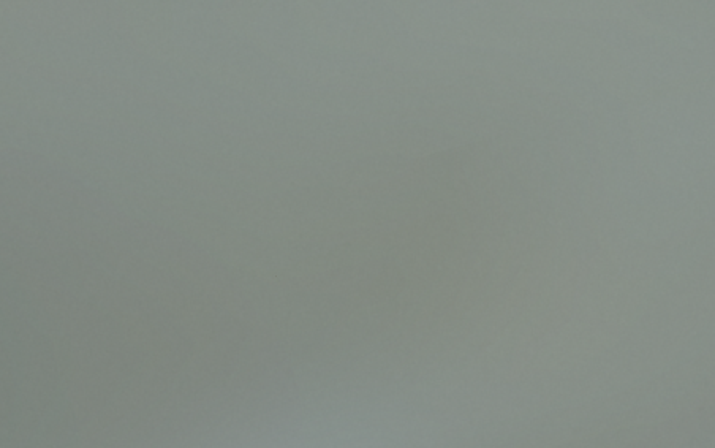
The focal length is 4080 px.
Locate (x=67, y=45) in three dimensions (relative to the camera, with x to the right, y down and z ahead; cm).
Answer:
(-9.7, -6.0, 136.3)

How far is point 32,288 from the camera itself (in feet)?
4.726

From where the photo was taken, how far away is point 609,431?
1599 mm

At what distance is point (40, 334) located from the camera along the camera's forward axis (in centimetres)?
145.9

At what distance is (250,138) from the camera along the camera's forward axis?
55.96 inches

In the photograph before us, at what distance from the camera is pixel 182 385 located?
150.2cm

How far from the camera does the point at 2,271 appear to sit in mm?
1430

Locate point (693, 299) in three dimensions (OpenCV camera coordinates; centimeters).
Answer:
(12.8, 2.9, 155.8)

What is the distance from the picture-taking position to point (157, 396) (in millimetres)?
1502

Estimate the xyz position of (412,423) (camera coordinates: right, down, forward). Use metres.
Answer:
(0.021, 0.076, 1.558)

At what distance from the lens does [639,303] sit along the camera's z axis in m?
1.550

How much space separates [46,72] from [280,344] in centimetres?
18.1

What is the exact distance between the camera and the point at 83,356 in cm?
147.4
